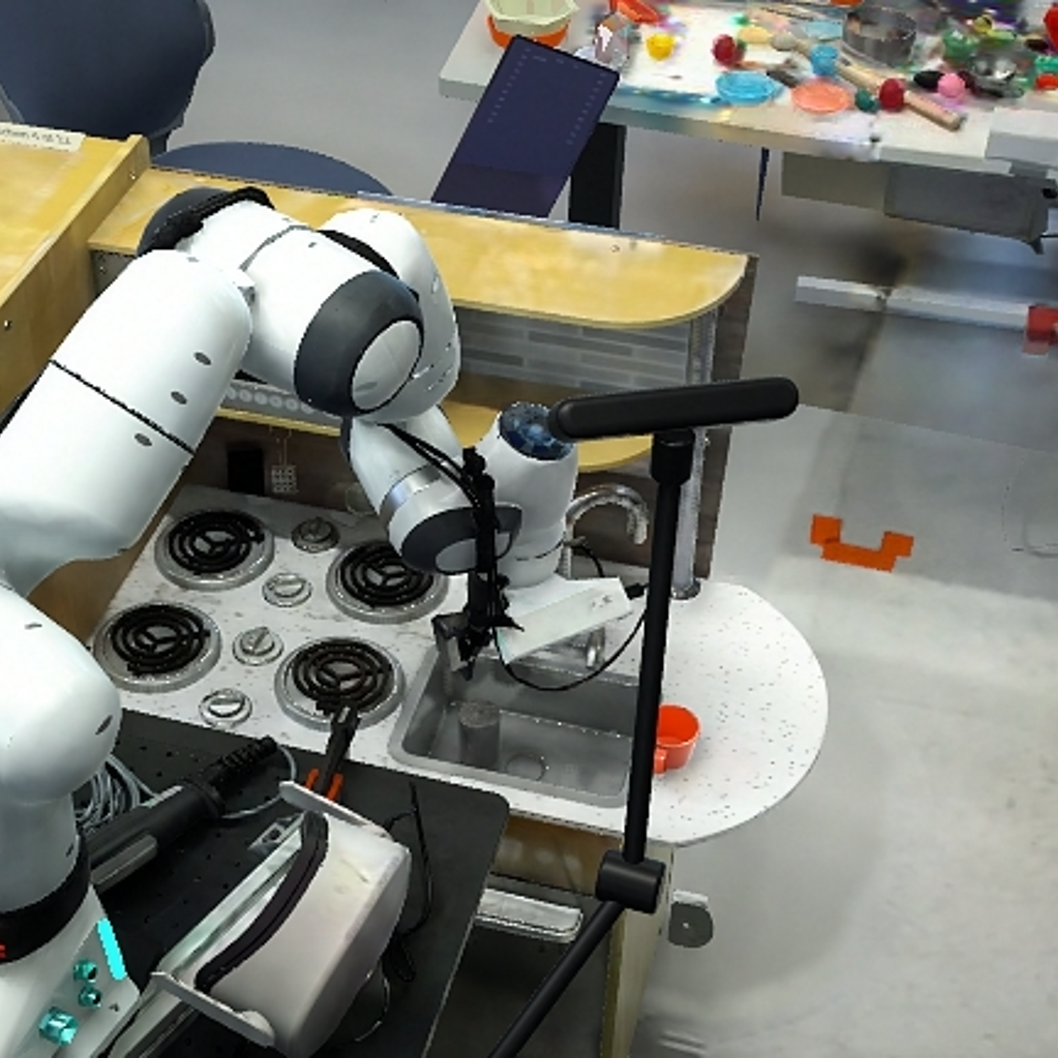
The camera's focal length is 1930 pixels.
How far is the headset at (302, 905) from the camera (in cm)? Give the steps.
Real size ≈ 19.2 cm
Edges: (227, 1028), (358, 815)
Size in pixels = √((358 − 227)² + (1028 − 815)²) = 250 px
Depth = focal length × real size / size in pixels = 1930 × 19.2 / 250 = 148.2 cm
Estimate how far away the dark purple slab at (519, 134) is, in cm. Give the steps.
Real size ≈ 13.0 cm
Edges: (475, 112), (575, 162)
Size in pixels = √((575 − 475)² + (162 − 112)²) = 112 px
Depth = focal length × real size / size in pixels = 1930 × 13.0 / 112 = 224.0 cm
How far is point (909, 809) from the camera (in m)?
2.62
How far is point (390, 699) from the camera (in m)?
1.97
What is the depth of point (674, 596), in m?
2.10
